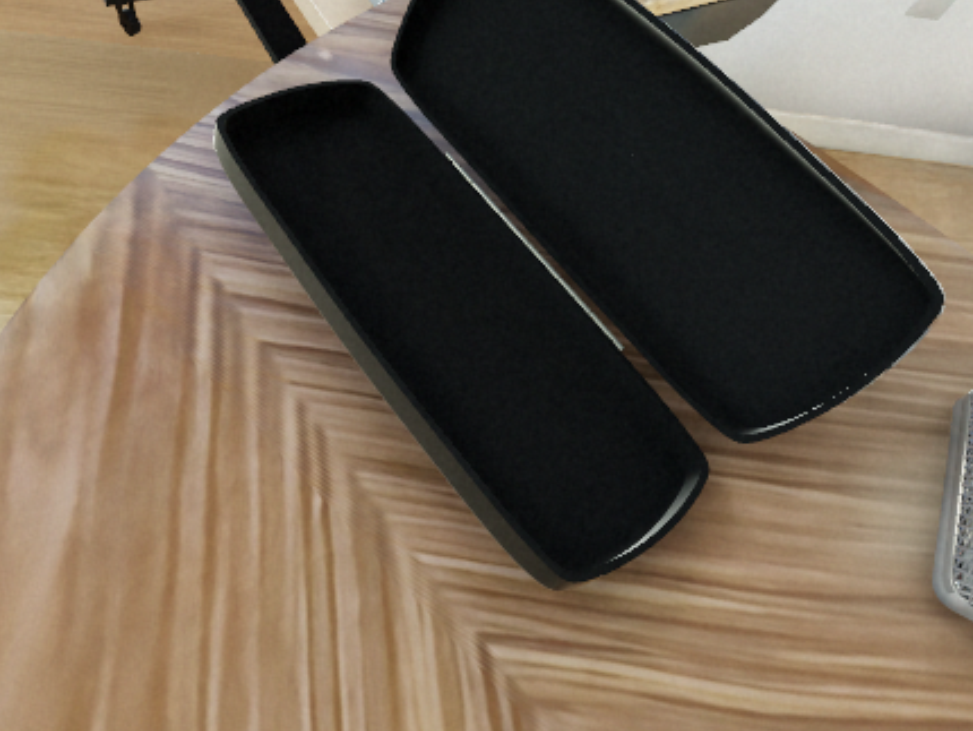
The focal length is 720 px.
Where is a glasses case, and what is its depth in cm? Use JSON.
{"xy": [718, 236], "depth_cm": 18.2}
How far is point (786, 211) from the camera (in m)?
0.17
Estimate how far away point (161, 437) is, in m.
0.18
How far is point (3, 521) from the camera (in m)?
0.16
